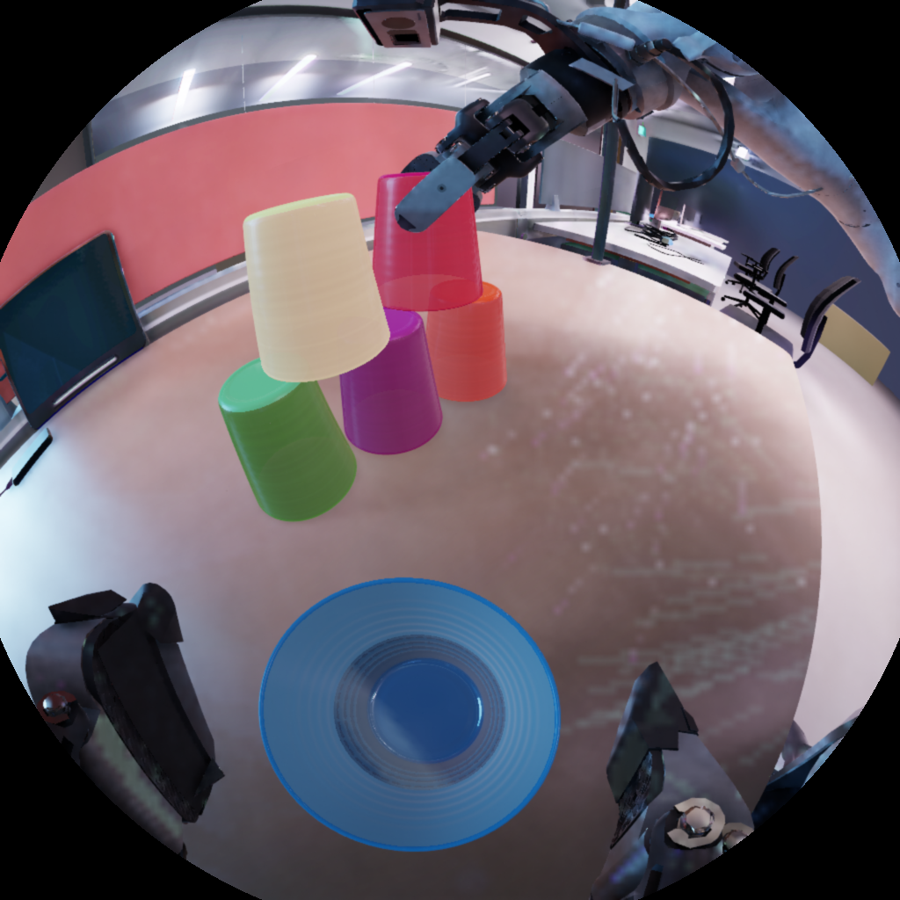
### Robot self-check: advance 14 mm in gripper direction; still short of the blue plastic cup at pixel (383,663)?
yes

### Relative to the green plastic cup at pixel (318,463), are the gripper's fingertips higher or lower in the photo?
lower

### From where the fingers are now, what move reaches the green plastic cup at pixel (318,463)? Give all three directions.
left 62 mm / up 51 mm / forward 108 mm

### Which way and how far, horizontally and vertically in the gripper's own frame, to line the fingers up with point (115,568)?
left 241 mm / down 30 mm

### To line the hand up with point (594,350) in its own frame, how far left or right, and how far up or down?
right 174 mm / up 165 mm

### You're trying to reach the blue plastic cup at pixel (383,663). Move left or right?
left

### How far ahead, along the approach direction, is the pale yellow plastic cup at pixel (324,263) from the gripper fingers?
53 mm

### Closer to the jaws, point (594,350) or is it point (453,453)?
point (453,453)

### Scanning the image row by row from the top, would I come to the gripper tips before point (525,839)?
yes

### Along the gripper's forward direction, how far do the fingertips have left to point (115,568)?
78 mm

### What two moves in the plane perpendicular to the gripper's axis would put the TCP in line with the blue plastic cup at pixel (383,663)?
left 12 mm / down 19 mm

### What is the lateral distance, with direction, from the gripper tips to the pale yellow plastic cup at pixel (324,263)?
left 41 mm

